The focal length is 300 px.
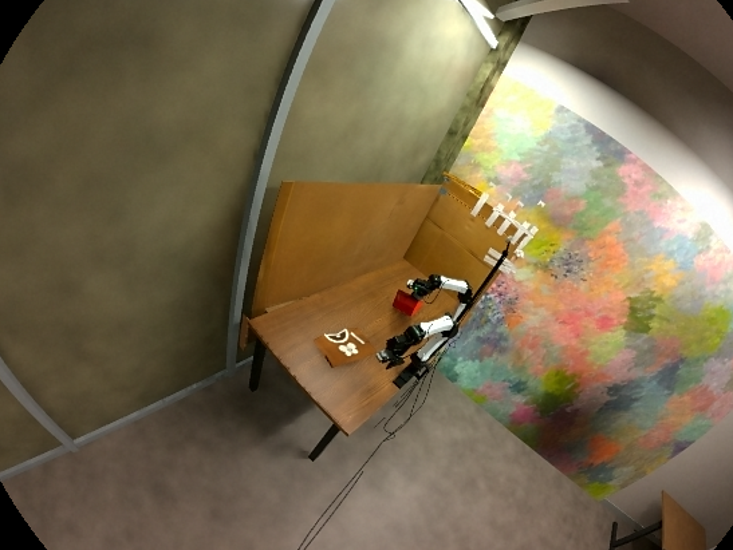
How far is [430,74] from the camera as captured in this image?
4.839 ft

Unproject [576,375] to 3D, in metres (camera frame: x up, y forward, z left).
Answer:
(-0.856, 1.978, -1.760)

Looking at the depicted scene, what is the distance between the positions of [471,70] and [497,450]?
126.21 inches

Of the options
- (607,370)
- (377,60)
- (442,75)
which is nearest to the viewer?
(377,60)

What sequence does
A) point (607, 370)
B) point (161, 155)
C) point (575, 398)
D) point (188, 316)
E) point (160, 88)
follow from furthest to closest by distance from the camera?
point (575, 398)
point (607, 370)
point (188, 316)
point (161, 155)
point (160, 88)

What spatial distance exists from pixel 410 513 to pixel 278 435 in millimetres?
1077

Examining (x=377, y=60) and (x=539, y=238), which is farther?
(x=539, y=238)

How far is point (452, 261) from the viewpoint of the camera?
2466 millimetres

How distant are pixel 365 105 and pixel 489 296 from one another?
1782mm

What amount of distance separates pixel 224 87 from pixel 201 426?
189.9 centimetres

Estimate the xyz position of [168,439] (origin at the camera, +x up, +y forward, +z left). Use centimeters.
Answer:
(-103.6, 140.0, 126.6)

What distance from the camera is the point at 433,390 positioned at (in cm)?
262.2

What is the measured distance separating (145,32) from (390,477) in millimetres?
2618

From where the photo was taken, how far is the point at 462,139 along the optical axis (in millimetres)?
2135

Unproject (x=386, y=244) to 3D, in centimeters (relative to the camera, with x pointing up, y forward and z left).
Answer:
(23.3, 224.8, -15.2)

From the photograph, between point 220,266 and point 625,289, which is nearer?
point 220,266

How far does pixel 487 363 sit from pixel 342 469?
5.140 ft

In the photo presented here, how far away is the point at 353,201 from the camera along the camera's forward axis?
1565 mm

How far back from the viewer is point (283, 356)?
1451 mm

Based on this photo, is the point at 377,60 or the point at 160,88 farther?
the point at 377,60

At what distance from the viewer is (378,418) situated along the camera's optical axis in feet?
7.170

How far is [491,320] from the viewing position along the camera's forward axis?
7.819 feet

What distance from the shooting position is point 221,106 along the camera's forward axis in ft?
2.729
